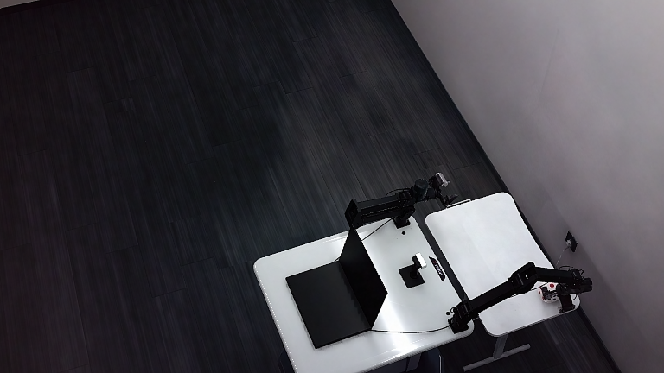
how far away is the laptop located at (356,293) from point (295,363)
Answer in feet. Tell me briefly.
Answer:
Around 1.4 ft, point to point.
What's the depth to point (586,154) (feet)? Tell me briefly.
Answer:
13.7 ft.
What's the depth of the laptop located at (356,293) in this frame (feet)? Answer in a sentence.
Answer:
The camera is 12.6 ft from the laptop located at (356,293).
